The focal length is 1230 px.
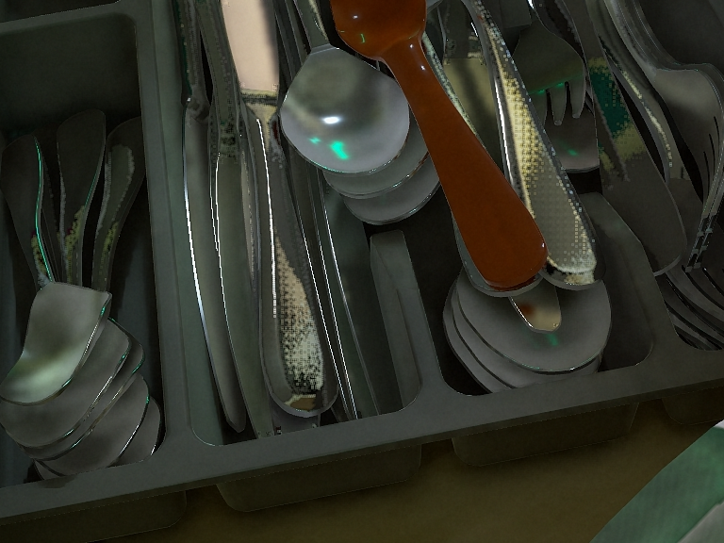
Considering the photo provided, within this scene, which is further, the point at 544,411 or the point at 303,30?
the point at 303,30

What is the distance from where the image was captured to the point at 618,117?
0.39 metres

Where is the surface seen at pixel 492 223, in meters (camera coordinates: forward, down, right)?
(0.343, -0.013, 0.037)

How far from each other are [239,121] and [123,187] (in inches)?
1.76

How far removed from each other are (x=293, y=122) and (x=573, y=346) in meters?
0.13

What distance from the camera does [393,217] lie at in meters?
0.37

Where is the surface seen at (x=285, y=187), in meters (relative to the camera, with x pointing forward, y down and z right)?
(0.394, -0.027, -0.025)

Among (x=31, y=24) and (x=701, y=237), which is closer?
(x=701, y=237)

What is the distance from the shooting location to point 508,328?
34.3 centimetres

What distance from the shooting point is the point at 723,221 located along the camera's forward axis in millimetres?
391

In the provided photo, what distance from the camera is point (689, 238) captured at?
37.5 cm

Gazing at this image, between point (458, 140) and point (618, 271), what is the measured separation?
6.3cm

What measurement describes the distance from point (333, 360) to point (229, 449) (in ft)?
0.19

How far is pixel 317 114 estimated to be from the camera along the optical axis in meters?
0.41

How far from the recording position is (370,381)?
13.63 inches

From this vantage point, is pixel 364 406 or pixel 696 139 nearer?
pixel 364 406

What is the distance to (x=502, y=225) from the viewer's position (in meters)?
0.34
